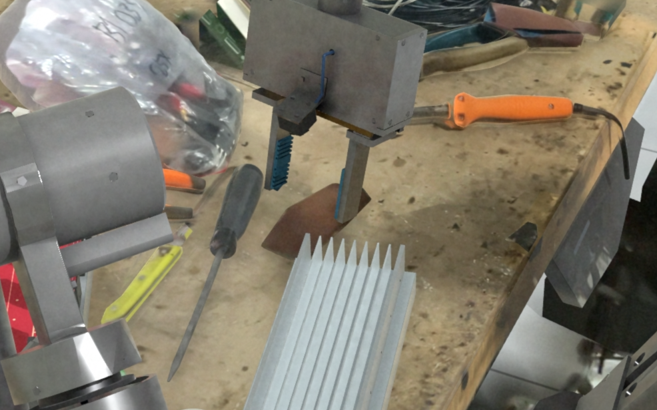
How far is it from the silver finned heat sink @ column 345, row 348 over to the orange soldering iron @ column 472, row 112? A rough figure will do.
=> Around 33 cm.
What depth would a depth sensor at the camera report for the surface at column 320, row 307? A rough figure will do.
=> Around 121 cm.
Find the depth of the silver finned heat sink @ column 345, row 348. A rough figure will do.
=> Around 118 cm.
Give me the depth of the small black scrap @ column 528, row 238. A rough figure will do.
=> Around 131 cm.
